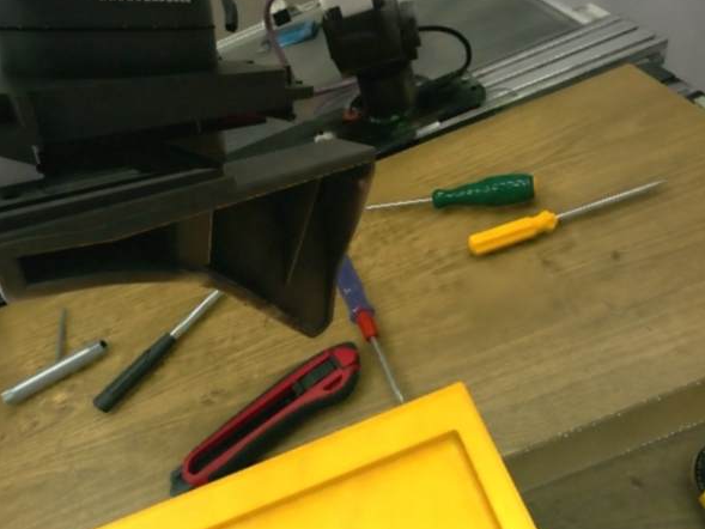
Q1. Find the distance between the hammer @ 107,395 and the camera.
A1. 38.4 cm.

Q2. what's the gap in depth from pixel 247,189 to the green screwdriver @ 504,196
A2. 27.7 cm.

Q3. i need the depth for pixel 696,335
A3. 28.9 cm.

Q4. Camera-to-yellow screwdriver @ 517,229 range?
A4. 36.4 cm.

Q5. Of pixel 551,277 and pixel 67,388, which lies nearer to the camera?
A5. Pixel 551,277.

